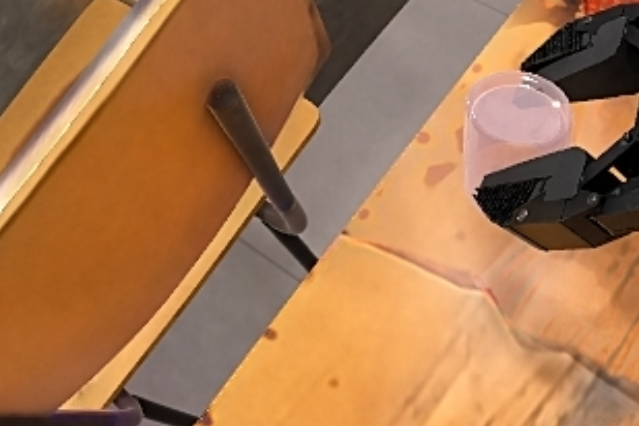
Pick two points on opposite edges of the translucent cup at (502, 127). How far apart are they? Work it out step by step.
Real span: about 4.6 cm
Opposite edges: (472, 86), (527, 160)
Span in the image = sqrt((527 - 472)^2 + (160 - 86)^2) = 92 px
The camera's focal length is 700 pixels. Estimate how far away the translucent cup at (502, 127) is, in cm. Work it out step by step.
Distance = focal length * real span / span in the image = 700 * 4.6 / 92 = 35.0 cm
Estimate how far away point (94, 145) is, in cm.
28.7
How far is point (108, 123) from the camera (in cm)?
28.8
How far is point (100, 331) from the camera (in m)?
0.384
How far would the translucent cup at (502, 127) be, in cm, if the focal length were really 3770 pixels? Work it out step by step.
Distance = focal length * real span / span in the image = 3770 * 4.6 / 92 = 188.5 cm
